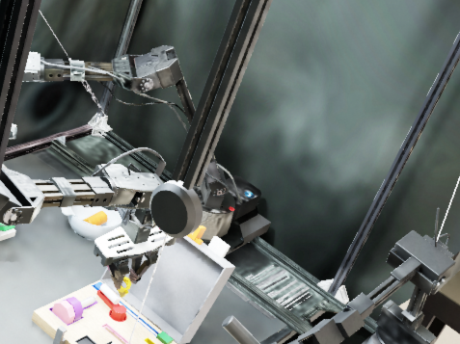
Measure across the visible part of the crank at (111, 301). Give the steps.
Real size ≈ 8.0 cm
Opposite edges: (101, 285), (123, 320)
Apparent size = √((123 - 101)² + (320 - 285)²) = 41 px
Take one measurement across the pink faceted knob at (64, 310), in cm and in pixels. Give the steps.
Real size ≈ 4.3 cm
Opposite edges: (56, 303), (74, 318)
Apparent size = √((74 - 56)² + (318 - 303)²) = 23 px
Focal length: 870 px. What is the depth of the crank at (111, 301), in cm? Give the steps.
Depth = focal length · real size / apparent size = 870 · 8.0 / 41 = 169.8 cm
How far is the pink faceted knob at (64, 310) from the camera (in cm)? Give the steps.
Depth = focal length · real size / apparent size = 870 · 4.3 / 23 = 162.7 cm
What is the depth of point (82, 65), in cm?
167.5
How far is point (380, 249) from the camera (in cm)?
189.6
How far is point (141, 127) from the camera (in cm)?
219.2
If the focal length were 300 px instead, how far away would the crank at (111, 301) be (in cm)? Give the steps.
Depth = focal length · real size / apparent size = 300 · 8.0 / 41 = 58.5 cm
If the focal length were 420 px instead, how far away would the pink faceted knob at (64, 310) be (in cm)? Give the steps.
Depth = focal length · real size / apparent size = 420 · 4.3 / 23 = 78.5 cm
